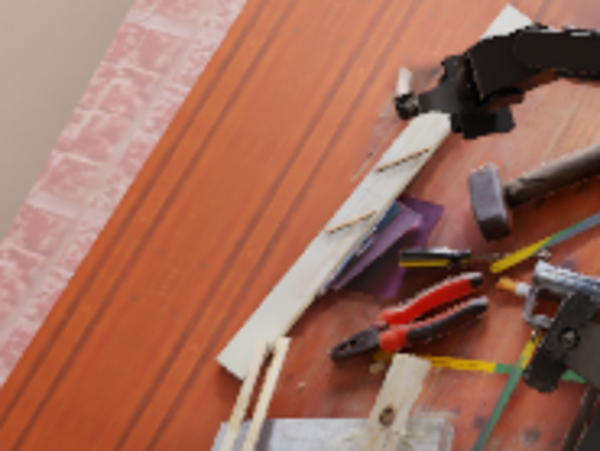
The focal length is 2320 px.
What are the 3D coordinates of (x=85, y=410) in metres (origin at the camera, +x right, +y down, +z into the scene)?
(-0.270, 0.233, 2.936)

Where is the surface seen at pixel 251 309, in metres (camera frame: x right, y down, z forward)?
(-0.061, 0.106, 2.925)

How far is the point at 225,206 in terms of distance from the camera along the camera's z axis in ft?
9.95

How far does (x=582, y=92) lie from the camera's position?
2.91 metres

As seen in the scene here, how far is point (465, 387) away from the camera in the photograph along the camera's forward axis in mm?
2740

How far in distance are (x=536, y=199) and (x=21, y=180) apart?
1667 millimetres

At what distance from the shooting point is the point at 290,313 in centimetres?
287.6

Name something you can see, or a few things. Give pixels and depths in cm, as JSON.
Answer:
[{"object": "long plank", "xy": [238, 348], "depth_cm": 288.0}, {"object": "dark purple sheet", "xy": [390, 277], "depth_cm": 286.6}, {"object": "red black pliers", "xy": [390, 339], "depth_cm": 279.0}]

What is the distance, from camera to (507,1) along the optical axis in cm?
304.3

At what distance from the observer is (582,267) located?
2770 mm

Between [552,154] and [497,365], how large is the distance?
0.986 ft

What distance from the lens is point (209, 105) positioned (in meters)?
3.14

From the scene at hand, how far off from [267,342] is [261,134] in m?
0.36

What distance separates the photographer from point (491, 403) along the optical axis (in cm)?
271.5
